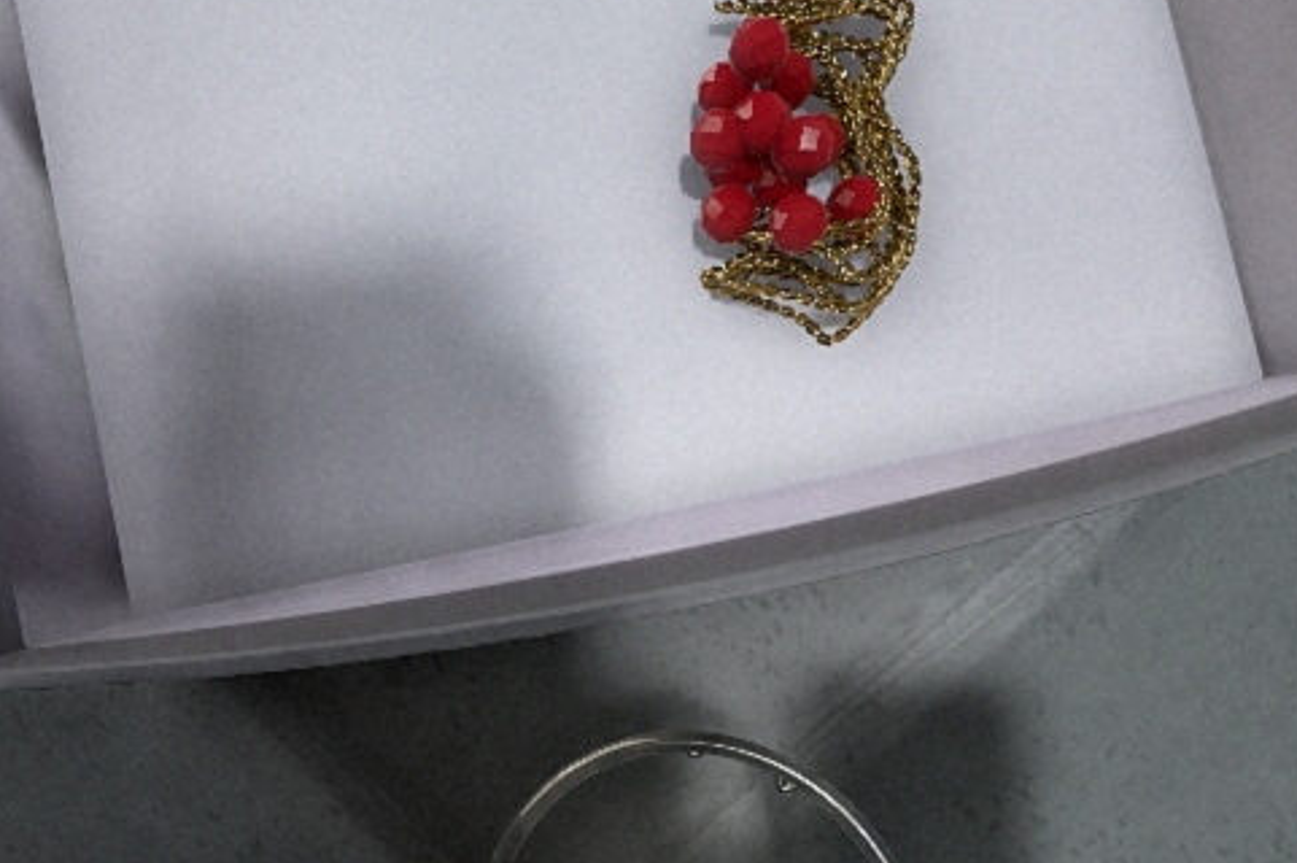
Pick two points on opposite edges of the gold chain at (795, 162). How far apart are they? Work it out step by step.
Real size ~ 3.3 cm
Opposite edges: (703, 167), (916, 157)
Size in the image = sqrt((916 - 703)**2 + (167 - 157)**2) = 213 px
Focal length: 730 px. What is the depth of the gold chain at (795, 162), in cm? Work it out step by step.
Distance from the camera = focal length * real size / size in the image = 730 * 3.3 / 213 = 11.3 cm
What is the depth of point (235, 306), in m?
0.121
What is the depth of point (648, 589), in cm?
8.5
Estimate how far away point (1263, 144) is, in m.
0.113
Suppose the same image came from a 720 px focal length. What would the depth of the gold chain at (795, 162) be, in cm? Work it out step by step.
Distance from the camera = focal length * real size / size in the image = 720 * 3.3 / 213 = 11.2 cm
